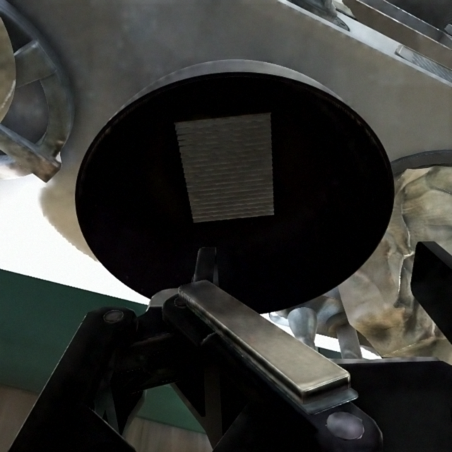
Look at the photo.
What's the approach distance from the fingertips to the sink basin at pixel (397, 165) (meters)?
0.159 m more.
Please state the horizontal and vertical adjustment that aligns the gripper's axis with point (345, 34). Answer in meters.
It's 0.037 m right and 0.089 m up.
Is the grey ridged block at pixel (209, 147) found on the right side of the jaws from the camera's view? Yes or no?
No
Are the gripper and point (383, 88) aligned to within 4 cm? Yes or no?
No
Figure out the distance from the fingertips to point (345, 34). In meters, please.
Around 0.158 m to point (345, 34).
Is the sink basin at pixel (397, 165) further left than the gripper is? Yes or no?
No
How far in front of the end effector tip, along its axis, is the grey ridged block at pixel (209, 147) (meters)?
Approximately 0.108 m.
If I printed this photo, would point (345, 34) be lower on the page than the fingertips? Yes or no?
No.
